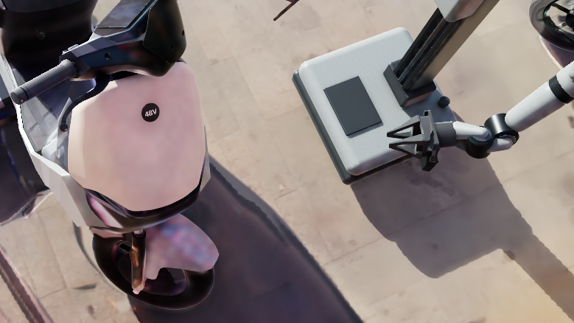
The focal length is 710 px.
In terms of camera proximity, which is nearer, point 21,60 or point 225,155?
point 21,60

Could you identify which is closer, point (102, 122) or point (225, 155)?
point (102, 122)

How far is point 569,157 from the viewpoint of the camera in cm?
291.8

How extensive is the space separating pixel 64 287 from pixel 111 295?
16.4cm

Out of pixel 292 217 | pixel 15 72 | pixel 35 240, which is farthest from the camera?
pixel 292 217

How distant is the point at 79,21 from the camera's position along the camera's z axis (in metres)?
2.344

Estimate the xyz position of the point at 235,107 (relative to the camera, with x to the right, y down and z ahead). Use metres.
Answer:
(-0.201, -0.211, 2.755)

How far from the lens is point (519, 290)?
2707 mm

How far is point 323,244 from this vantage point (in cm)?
264.2

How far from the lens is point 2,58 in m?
2.322

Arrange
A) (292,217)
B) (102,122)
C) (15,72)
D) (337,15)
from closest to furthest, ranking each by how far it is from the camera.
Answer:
1. (102,122)
2. (15,72)
3. (292,217)
4. (337,15)

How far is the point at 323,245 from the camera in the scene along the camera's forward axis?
2.640 meters

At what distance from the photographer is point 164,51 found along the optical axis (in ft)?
5.385

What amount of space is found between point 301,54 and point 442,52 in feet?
2.391

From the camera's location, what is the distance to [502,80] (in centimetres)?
298.1

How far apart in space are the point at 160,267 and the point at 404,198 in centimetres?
104.2

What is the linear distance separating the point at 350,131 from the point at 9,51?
1.198 m

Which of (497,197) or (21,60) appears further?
(497,197)

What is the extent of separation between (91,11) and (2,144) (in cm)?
62.5

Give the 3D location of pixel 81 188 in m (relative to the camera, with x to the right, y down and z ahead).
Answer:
(-0.546, 0.071, 1.868)

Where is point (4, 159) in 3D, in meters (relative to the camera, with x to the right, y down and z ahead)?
(-1.028, -0.007, 2.553)

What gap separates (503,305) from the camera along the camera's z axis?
8.790ft

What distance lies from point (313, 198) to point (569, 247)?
3.356 feet
